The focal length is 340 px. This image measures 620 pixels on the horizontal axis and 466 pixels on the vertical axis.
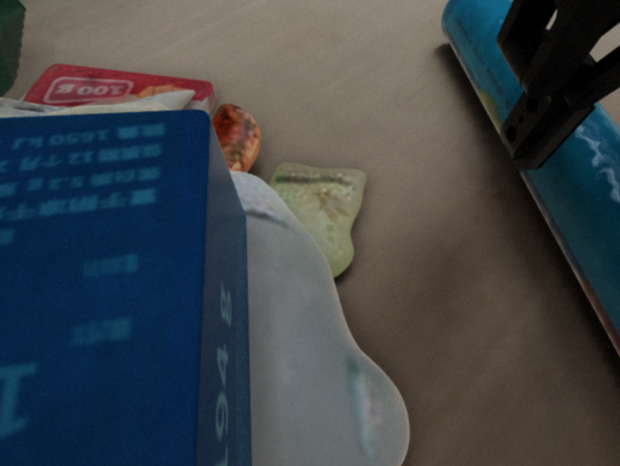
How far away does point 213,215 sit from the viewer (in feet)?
0.218

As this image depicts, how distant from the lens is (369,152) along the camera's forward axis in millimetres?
196

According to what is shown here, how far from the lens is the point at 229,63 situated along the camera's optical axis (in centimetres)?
23.4

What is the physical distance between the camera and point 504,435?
133mm

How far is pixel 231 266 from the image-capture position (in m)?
0.080

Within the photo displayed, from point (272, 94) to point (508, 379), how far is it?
0.671ft

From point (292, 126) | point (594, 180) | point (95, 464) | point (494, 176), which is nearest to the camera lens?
point (95, 464)

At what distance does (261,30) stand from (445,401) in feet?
0.871

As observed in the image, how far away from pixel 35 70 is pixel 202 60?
113mm

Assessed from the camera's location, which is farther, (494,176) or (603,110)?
(494,176)

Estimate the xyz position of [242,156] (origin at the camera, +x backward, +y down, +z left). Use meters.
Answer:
(-0.165, -0.038, 0.032)

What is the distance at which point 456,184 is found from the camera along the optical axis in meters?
0.184

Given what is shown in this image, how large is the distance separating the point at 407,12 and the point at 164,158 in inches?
10.69

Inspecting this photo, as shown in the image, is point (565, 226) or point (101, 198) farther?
point (565, 226)

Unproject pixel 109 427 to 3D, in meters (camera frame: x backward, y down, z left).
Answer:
(-0.047, 0.025, 0.026)

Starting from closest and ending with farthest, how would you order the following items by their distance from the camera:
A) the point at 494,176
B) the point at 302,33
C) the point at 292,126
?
the point at 494,176, the point at 292,126, the point at 302,33

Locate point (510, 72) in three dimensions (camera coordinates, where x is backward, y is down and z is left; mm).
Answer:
(-170, -87, -108)

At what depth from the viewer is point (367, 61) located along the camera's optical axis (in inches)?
9.10

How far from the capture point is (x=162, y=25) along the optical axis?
10.07 inches

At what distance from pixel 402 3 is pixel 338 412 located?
29.7 centimetres

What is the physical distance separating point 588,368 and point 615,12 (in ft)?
0.453

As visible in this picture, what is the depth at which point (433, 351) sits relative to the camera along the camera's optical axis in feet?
0.484

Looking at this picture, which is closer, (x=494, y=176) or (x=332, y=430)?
(x=332, y=430)
